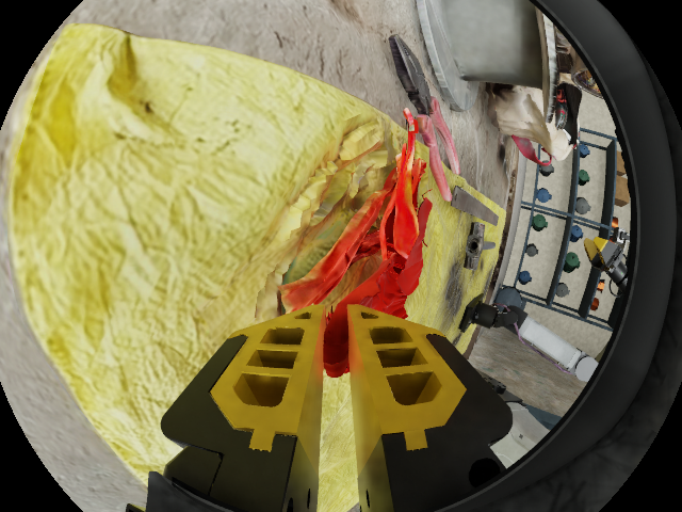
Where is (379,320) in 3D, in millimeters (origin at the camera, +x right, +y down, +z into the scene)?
(12, 20, 76)

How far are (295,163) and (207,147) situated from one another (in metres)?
0.04

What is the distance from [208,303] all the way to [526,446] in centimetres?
28.2

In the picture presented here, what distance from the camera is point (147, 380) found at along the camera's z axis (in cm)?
7.1

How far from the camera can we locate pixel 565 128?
39.6 cm

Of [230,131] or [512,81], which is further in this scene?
[512,81]

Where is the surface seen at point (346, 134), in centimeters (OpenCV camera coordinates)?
(0.3, -6.6, 12.6)

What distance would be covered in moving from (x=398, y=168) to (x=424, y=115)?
0.10 meters

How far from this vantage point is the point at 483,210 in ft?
1.45

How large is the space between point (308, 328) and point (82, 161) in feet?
0.28

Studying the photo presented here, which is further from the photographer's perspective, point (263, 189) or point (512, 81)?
point (512, 81)

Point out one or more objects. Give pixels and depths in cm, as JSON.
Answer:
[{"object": "red cloth", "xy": [409, 229], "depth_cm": 13.5}, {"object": "steel hammer", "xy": [477, 228], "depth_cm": 40.2}, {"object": "red handled pliers", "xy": [399, 47], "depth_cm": 14.7}, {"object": "long saw blade", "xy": [474, 206], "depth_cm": 38.3}]

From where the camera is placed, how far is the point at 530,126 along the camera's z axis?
1.189ft

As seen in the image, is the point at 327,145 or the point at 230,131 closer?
the point at 230,131

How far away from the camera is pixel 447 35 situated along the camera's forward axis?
18.8cm

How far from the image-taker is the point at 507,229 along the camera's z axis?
2.652 ft

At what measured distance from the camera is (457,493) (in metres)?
0.02

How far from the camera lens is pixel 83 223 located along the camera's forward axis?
40 mm
